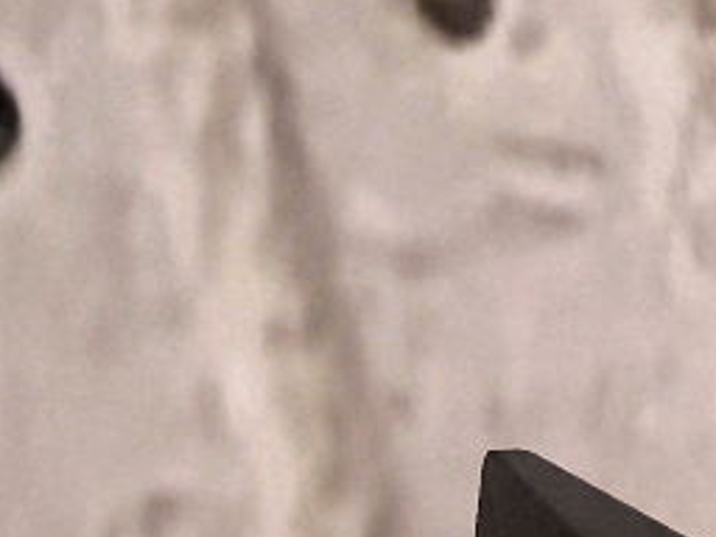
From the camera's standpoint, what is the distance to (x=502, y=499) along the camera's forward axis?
6.9 cm

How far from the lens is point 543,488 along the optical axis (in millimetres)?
63

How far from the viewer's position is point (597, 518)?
0.190ft

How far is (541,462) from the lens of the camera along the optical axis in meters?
0.069

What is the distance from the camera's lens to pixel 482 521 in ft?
0.242

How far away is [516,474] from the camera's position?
0.066m

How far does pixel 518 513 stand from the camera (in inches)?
2.55

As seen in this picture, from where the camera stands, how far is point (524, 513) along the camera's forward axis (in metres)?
0.064
